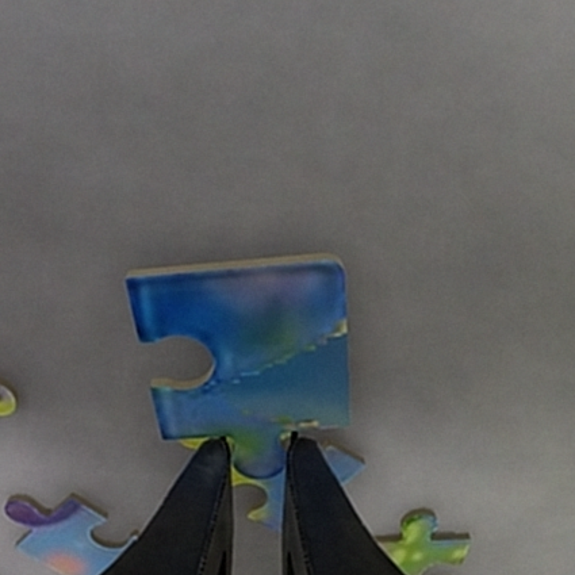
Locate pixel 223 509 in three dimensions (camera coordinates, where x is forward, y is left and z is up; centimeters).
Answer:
(9.2, 0.9, -3.1)

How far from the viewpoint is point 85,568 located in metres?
0.17

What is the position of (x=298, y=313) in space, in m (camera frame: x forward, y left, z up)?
(0.096, -0.001, -0.004)

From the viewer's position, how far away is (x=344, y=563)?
72mm

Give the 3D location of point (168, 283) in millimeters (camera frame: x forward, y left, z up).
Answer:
(93, 16, 1)

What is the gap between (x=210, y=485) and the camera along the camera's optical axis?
0.301 feet

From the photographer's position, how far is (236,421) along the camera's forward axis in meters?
0.11

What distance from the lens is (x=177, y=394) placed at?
0.10m

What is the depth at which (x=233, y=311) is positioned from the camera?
96 mm

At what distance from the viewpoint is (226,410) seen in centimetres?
10.4

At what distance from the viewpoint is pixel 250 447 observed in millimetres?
108

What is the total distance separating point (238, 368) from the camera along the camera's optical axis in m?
0.10
